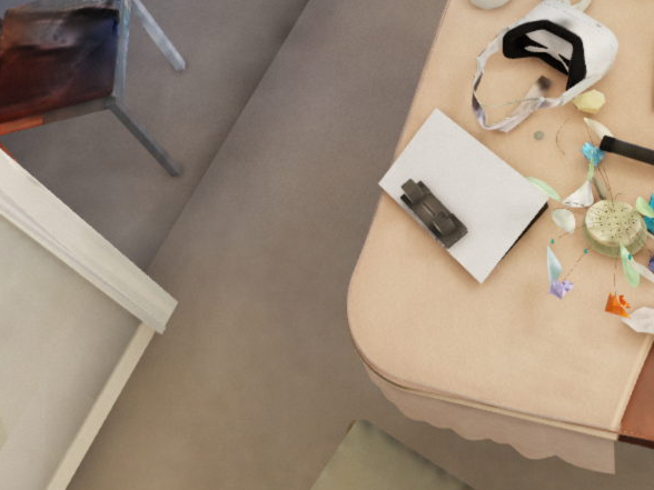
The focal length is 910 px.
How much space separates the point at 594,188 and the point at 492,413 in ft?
1.392

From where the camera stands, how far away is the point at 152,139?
2718 millimetres

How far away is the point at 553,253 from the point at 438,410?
1.123ft

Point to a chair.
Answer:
(102,48)

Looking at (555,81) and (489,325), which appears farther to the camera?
(555,81)

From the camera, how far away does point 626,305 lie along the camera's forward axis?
52.56 inches

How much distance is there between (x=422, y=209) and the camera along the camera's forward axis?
1.610m

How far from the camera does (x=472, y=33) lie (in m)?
1.787

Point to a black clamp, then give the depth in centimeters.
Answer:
[432,219], 155.3 centimeters

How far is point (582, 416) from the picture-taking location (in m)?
1.411

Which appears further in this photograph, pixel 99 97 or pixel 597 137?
pixel 99 97

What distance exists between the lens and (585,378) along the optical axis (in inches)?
56.46

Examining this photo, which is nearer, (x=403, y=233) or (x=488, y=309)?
(x=488, y=309)

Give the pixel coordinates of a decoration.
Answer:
(610, 233)

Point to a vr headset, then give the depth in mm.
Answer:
[573, 48], 1595 mm

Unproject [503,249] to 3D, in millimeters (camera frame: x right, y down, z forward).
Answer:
(296, 7, 1537)

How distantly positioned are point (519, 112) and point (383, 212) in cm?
30.0

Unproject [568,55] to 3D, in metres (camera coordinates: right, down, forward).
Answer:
(0.427, -0.336, 1.615)

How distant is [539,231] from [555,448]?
369 millimetres

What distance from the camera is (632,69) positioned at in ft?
5.403

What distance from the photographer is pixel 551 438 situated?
1.515 metres
